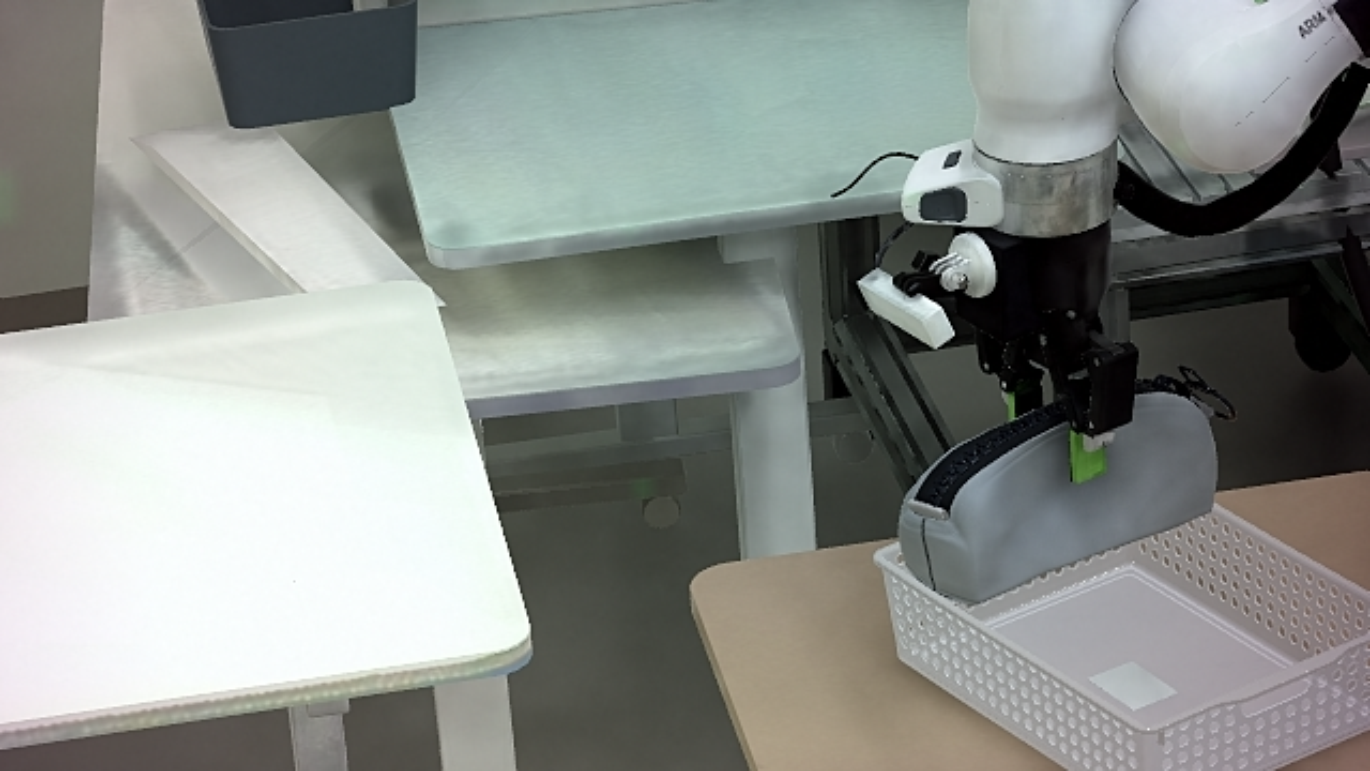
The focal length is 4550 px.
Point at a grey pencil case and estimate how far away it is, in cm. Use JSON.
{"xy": [992, 527], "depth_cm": 281.7}
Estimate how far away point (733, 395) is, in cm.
403.1
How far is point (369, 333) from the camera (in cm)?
342.1
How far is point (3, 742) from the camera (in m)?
2.94
